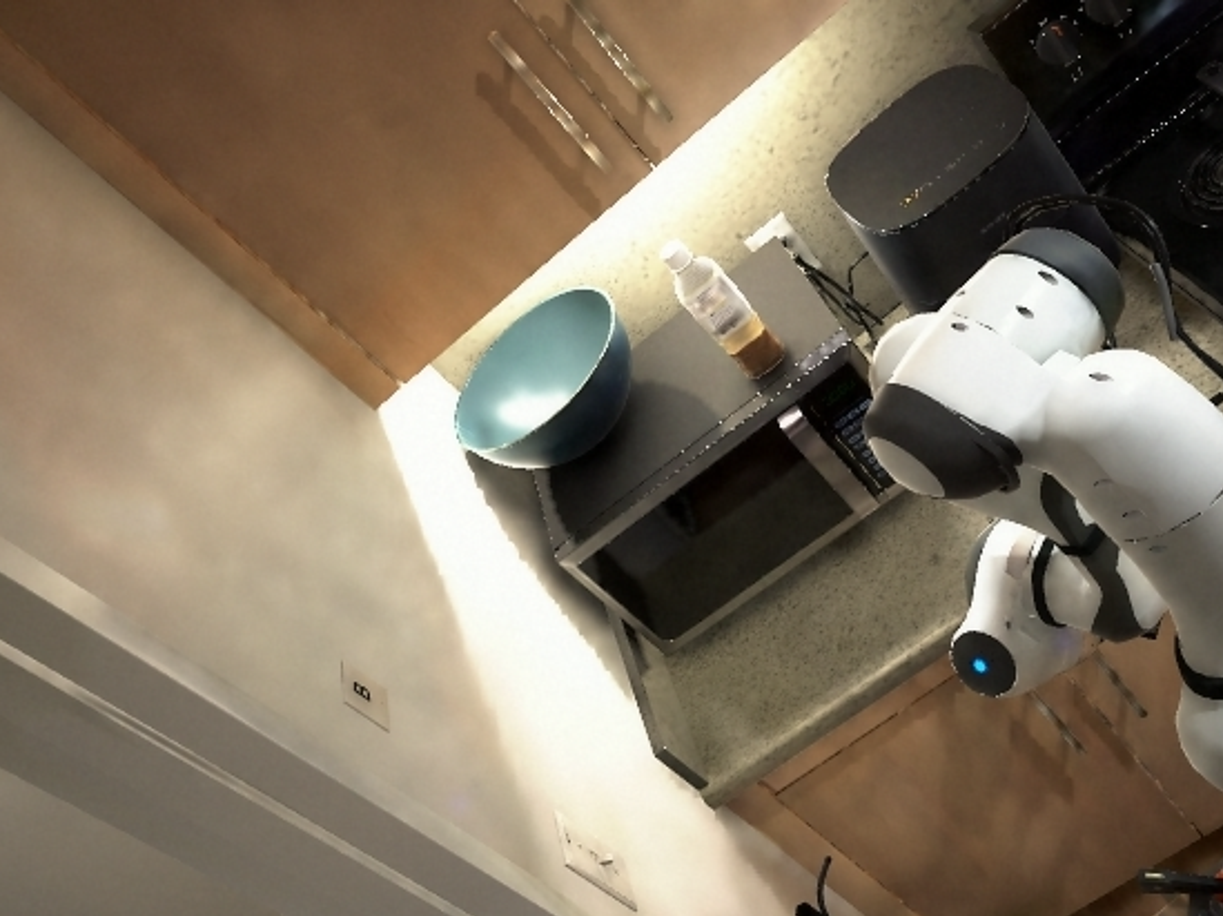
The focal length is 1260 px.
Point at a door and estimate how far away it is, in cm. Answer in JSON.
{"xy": [1019, 783], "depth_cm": 181.0}
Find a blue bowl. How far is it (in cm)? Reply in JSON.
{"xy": [537, 420], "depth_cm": 189.2}
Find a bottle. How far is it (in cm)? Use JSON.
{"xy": [727, 326], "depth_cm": 156.9}
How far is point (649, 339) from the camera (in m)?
1.862
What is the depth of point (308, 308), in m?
1.493
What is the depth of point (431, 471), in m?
1.620
